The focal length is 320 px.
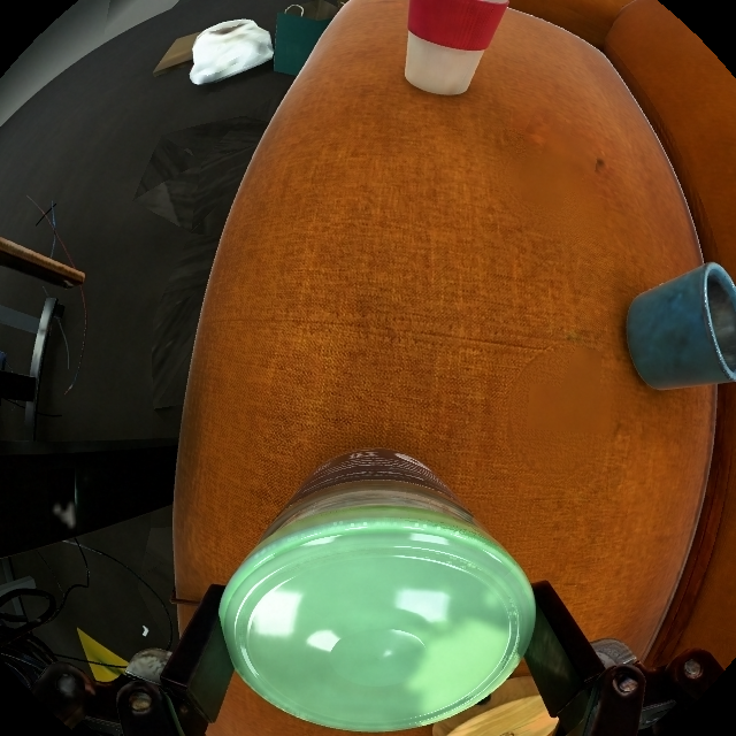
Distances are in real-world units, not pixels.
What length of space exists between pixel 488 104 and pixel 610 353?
0.27m

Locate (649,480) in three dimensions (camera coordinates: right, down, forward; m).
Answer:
(0.232, 0.092, 0.183)

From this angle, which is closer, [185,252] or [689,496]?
[689,496]

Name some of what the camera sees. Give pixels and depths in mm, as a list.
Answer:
- blue mug (697, 345): 125 mm
- light green jar lid (413, 611): 59 mm

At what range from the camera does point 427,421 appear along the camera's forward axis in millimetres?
193

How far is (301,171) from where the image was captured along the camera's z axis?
23.4 centimetres

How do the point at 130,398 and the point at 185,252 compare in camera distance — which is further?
the point at 185,252

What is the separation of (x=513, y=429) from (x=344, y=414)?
10.9 centimetres

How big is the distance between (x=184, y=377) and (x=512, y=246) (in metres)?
0.71

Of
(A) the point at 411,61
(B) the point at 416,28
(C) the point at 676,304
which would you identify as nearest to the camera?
(C) the point at 676,304

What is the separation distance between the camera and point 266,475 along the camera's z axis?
0.20m

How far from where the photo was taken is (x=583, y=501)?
0.600ft

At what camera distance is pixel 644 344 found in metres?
0.17

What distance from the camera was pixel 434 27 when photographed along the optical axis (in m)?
0.15

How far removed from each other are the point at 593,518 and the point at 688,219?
379 mm

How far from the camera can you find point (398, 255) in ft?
0.68

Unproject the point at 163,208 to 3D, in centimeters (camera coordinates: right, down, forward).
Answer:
(-61.3, -47.8, 75.1)

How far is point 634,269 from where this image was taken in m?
0.21
